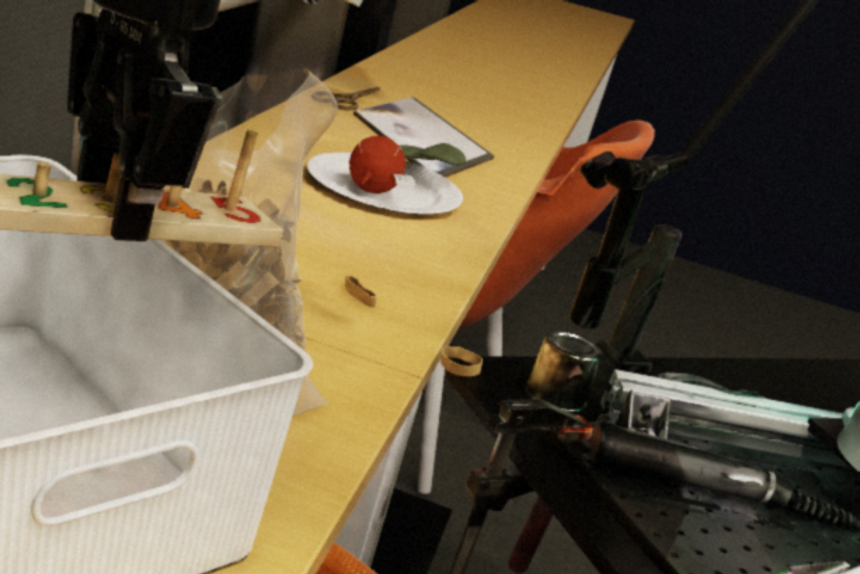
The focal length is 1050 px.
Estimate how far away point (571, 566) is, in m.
2.102
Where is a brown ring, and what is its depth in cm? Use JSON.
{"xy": [448, 366], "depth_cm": 105.9}
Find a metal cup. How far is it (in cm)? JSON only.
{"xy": [574, 361], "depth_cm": 100.9}
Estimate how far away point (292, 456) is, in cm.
87.3
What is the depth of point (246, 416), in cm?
65.3
